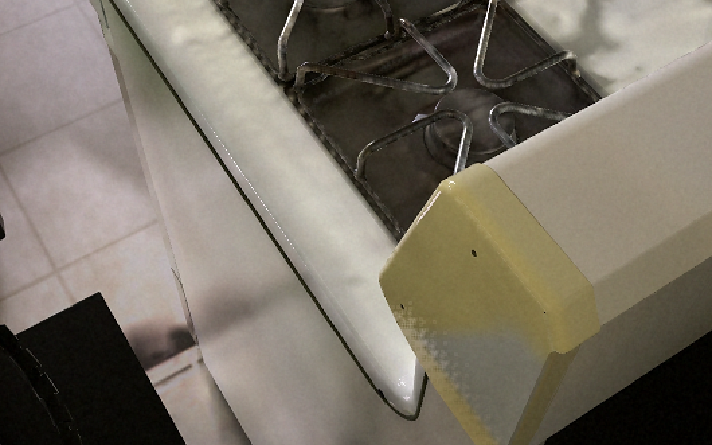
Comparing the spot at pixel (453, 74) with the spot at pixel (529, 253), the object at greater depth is the spot at pixel (453, 74).
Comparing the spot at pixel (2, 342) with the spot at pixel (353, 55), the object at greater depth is the spot at pixel (353, 55).
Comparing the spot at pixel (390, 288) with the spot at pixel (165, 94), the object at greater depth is the spot at pixel (165, 94).
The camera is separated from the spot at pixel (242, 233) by 0.832 m.
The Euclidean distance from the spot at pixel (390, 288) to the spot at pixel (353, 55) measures 0.334 m.
